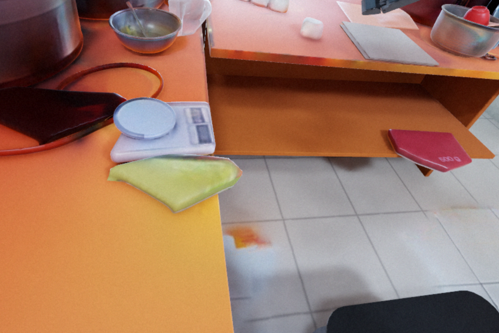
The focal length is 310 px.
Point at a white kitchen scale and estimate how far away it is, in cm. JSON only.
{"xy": [156, 131], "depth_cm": 58.0}
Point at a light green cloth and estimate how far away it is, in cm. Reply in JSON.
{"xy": [198, 181], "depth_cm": 52.5}
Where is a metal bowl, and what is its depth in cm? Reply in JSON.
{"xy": [161, 26], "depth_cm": 94.0}
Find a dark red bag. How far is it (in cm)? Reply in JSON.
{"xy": [32, 116], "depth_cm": 57.0}
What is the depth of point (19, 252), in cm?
42.1
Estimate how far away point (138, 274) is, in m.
0.42
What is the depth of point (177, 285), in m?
0.42
